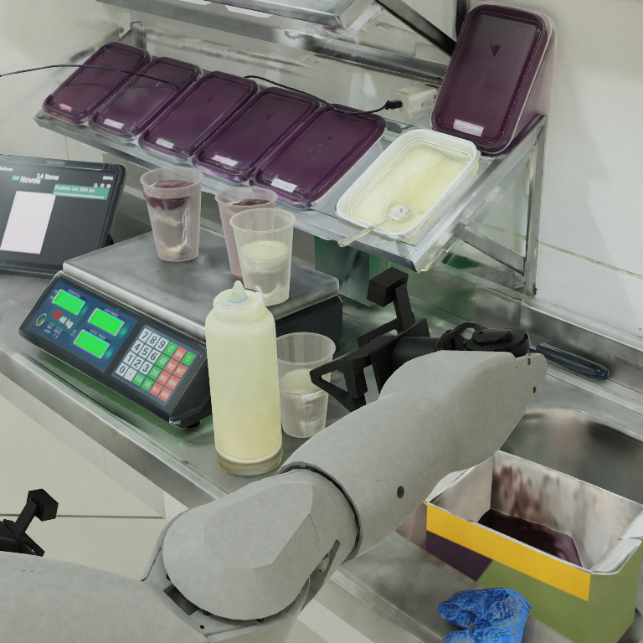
open gripper how much for the pale yellow squeeze bottle located at x=233, y=379? I need it in meters. Format: JSON
Answer:
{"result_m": 0.07}
Which of the purple lid located at x=480, y=116 and the pale yellow squeeze bottle located at x=233, y=379 is at the greater distance from the camera? Format: JSON
Answer:
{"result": "purple lid"}
So how far is the purple lid located at x=480, y=116 from the pale yellow squeeze bottle located at x=233, y=379? I need it in meters. Format: JSON
Answer:
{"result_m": 0.48}
